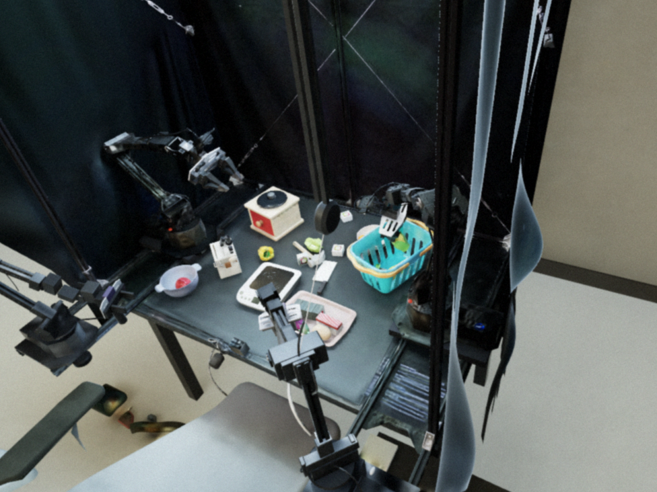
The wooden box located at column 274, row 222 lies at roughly 1.70 metres from the camera.
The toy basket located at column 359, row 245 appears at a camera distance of 1.48 metres.
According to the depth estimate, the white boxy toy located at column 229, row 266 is 1.61 metres from the camera.
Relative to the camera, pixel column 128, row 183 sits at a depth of 1.70 metres.
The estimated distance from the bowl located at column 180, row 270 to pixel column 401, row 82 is 0.95 metres.
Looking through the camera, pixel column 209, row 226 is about 1.79 metres away.
